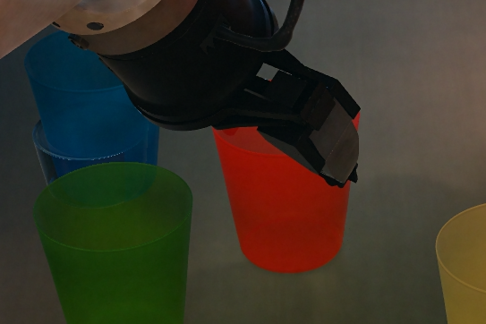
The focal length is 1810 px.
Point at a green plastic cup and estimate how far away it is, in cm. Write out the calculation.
Position in the image: (119, 227)
Endpoints: (49, 266), (187, 266)
Apparent size = 187 − 49 = 138 px
Real size ≈ 6.7 cm
Depth = focal length × real size / apparent size = 1810 × 6.7 / 138 = 87.9 cm
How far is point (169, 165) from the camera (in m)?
1.060
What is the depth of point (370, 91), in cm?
112.1
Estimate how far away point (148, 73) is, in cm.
82.2
